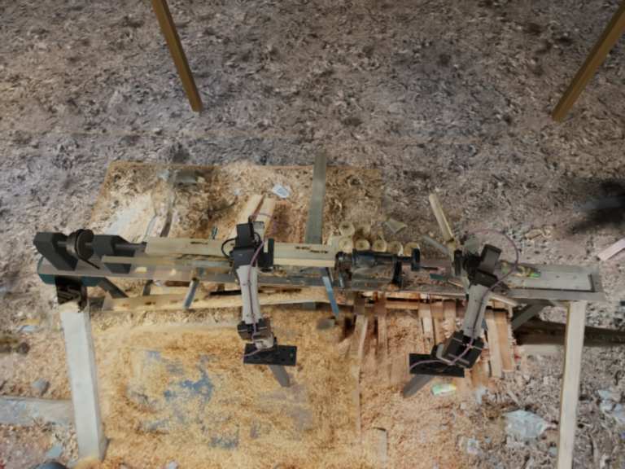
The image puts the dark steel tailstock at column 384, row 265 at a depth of 1.75m.
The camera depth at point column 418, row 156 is 3.15m.
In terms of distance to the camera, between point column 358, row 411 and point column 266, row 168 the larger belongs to point column 266, row 168.
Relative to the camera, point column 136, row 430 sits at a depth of 2.29m.
